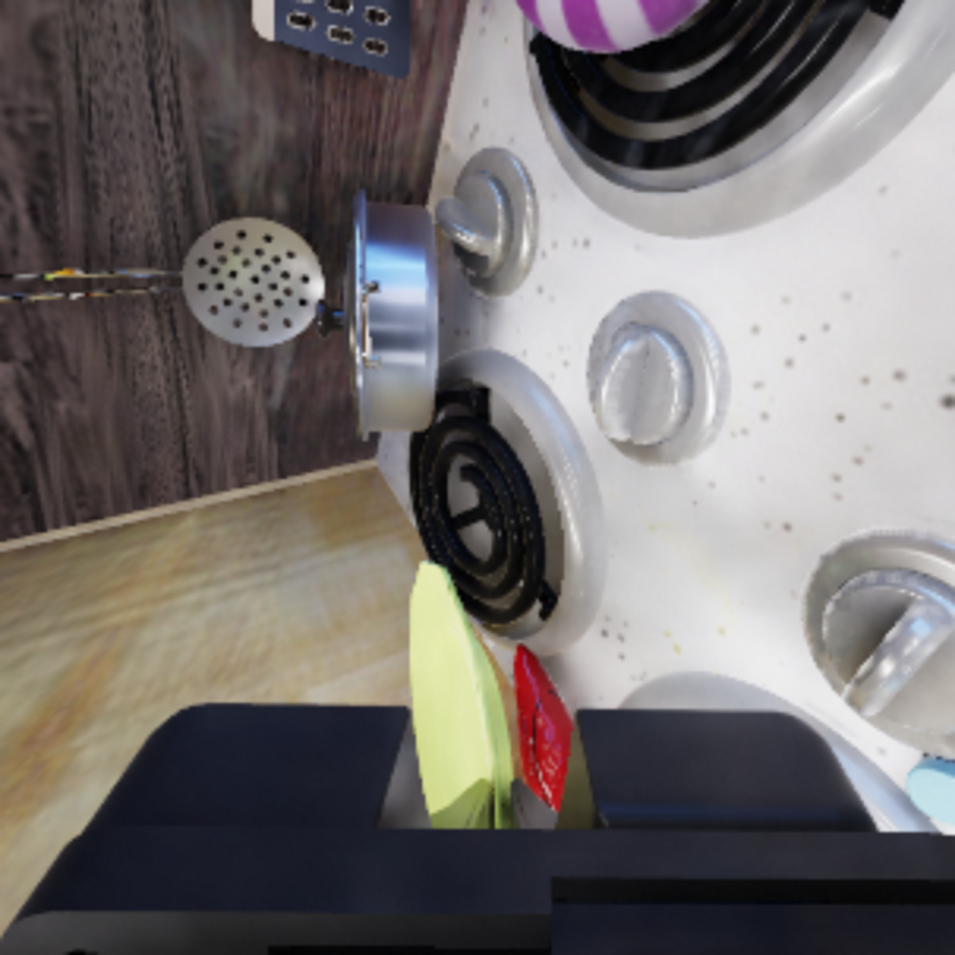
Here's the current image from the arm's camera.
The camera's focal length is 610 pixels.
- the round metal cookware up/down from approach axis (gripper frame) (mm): up by 92
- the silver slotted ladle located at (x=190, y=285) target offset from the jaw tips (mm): left by 113, up by 105, forward by 124
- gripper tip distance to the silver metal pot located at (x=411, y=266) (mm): 160
